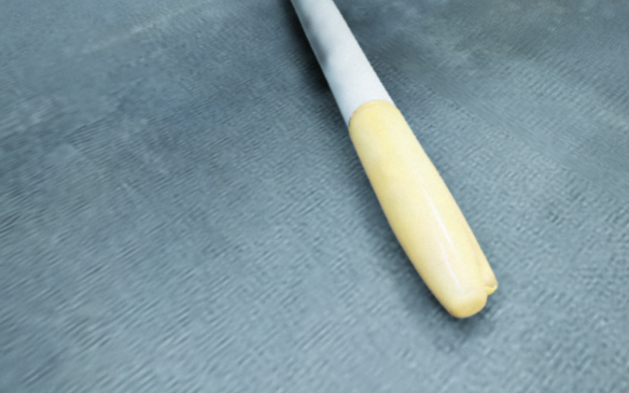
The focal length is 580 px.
Q1. depth check: the pen cap at pixel <420, 201> vs the white pen at pixel <360, 88>, which is farther
A1. white pen

Q2. depth check: the surface at <519, 83> vs the surface at <609, 248>, which is farther
A2. surface at <519, 83>

Q3. depth check: the surface at <36, 263> vs the surface at <450, 121>, which is farther
A3. surface at <450, 121>

Q4. Not the pixel distance, the real one: how far is the white pen at pixel <360, 88> from the surface at <609, 248> (cm)? Number only.
A4. 6.4

Q5. Can you tell how far the surface at <60, 216> is from the camera (cm)? Number only.
A5. 12.4

